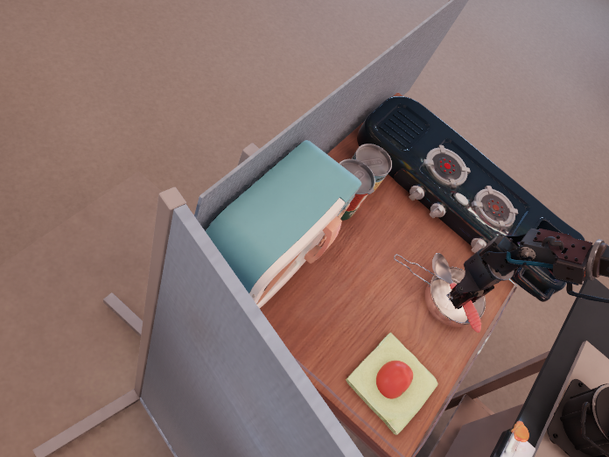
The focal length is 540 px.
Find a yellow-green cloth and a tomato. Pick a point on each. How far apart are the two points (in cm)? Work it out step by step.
Yellow-green cloth: at (395, 417), depth ~ 75.4 cm
Tomato: at (391, 379), depth ~ 75.6 cm
Offset across the image ~ 5.2 cm
Depth offset = 75.6 - 75.4 = 0.2 cm
Straight-line distance = sqrt(offset across the image**2 + depth offset**2) = sqrt(5.2**2 + 0.2**2) = 5.2 cm
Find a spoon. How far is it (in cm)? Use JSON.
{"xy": [444, 272], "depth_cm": 85.8}
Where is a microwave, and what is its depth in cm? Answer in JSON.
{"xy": [275, 240], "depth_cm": 65.8}
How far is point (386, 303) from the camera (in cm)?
84.8
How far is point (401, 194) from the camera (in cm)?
96.4
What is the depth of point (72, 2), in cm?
189.7
